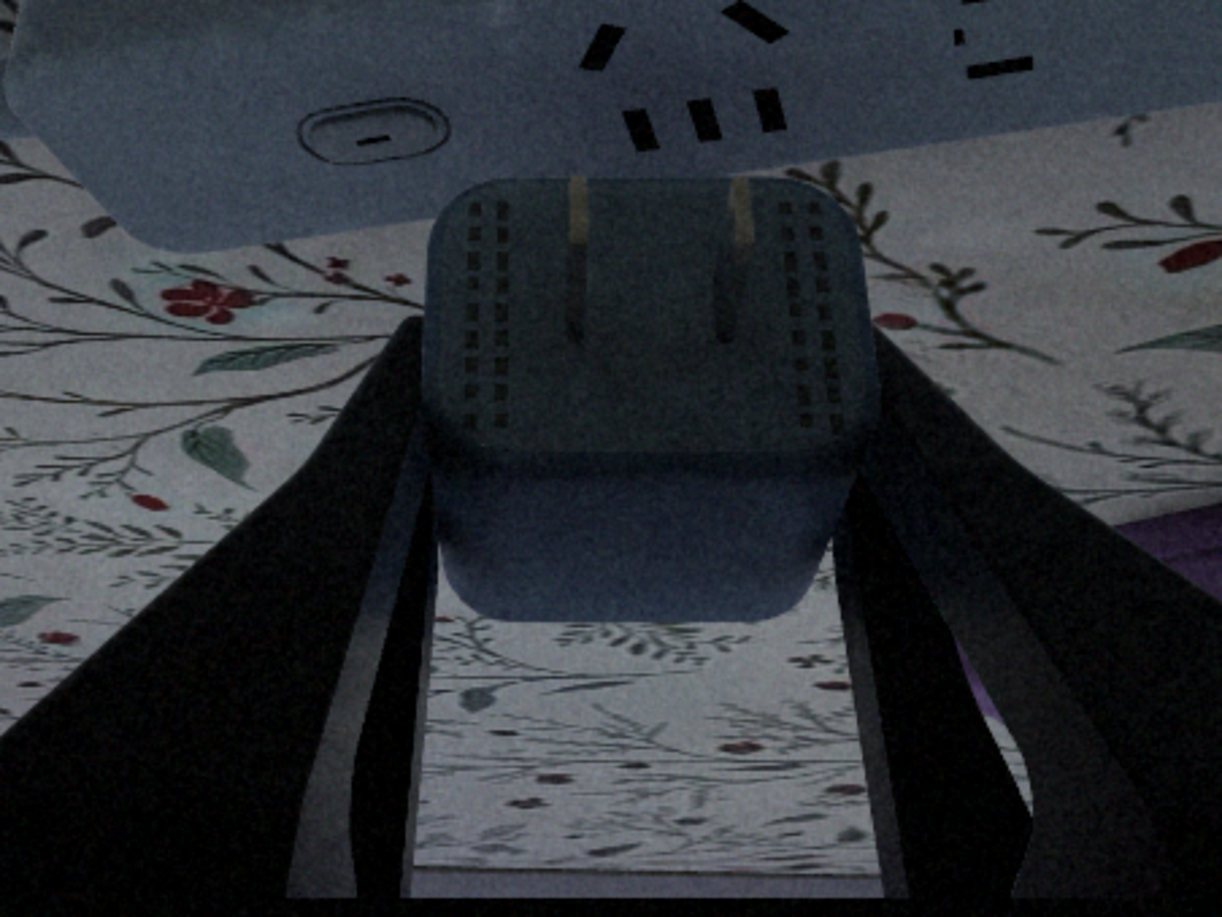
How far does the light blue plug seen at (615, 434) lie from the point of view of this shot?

I'd estimate 13.3 cm.

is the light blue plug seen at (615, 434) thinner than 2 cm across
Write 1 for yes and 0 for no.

0

